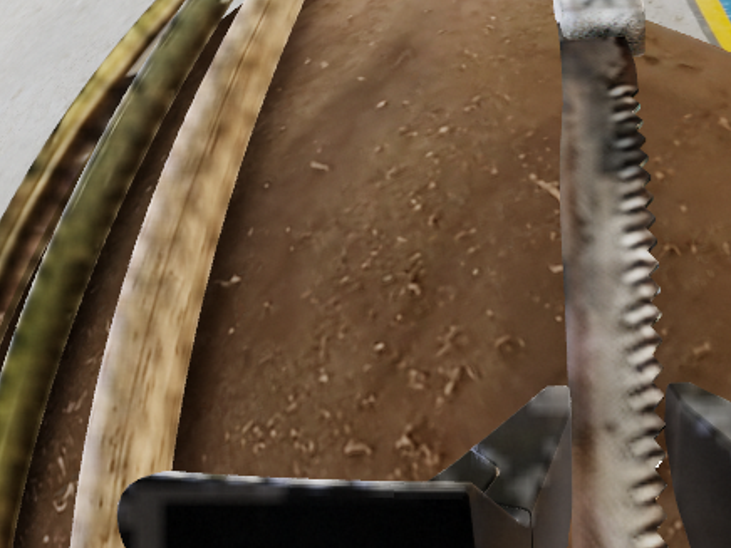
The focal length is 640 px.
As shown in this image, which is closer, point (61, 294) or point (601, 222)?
point (601, 222)

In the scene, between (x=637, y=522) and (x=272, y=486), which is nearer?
(x=272, y=486)

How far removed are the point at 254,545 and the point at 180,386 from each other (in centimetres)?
19.3

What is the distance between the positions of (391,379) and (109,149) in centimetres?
19.6

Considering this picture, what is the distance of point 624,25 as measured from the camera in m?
0.145

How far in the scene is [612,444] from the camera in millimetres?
101

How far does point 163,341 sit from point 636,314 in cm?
16.8

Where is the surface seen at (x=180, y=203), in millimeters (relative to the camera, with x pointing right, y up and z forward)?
(-76, 28, 250)

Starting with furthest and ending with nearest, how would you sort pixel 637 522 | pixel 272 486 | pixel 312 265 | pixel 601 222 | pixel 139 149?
pixel 139 149 > pixel 312 265 > pixel 601 222 > pixel 637 522 > pixel 272 486

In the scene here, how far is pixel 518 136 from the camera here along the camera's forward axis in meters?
0.251

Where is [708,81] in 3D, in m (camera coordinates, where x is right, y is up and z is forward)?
(0.141, 0.087, 0.236)

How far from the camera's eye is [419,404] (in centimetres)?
20.4

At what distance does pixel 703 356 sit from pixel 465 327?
0.262 ft

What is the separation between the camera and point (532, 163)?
24.1cm

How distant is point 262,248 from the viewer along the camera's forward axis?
0.267 meters

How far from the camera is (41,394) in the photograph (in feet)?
0.843

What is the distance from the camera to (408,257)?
9.32 inches

